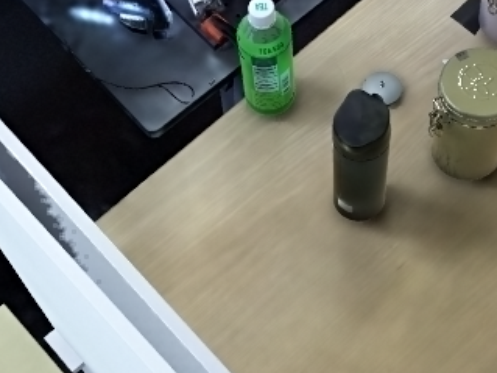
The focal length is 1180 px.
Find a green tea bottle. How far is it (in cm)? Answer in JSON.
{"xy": [271, 80], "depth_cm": 145.7}
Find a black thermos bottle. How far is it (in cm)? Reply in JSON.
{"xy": [351, 186], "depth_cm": 137.3}
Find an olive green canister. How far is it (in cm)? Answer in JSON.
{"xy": [480, 106], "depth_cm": 132.4}
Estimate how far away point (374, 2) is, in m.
1.596
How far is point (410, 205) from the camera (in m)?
1.468
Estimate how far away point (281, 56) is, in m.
1.418
